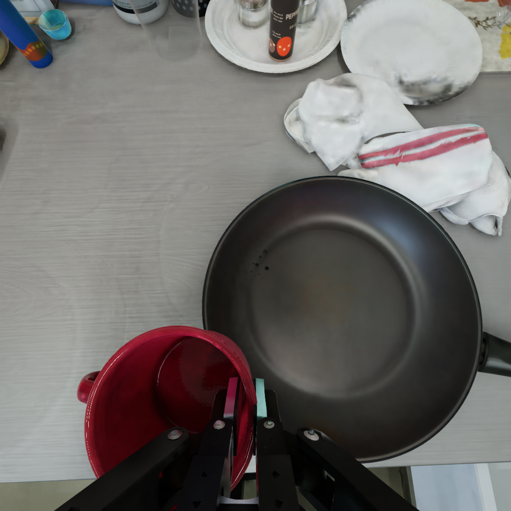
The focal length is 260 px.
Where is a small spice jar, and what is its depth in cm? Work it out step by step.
Position in the image: (279, 35)
Edge pixels: (269, 29), (295, 31)
Span in pixels = sqrt((295 - 269)**2 + (31 - 29)**2) = 26 px
True span ~ 4.0 cm
Distance from the camera = focal length * true span / span in pixels = 260 * 4.0 / 26 = 40.0 cm
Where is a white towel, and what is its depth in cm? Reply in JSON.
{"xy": [368, 105], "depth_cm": 35.8}
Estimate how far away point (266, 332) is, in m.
0.334
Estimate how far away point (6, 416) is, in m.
0.320
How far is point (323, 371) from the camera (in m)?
0.323
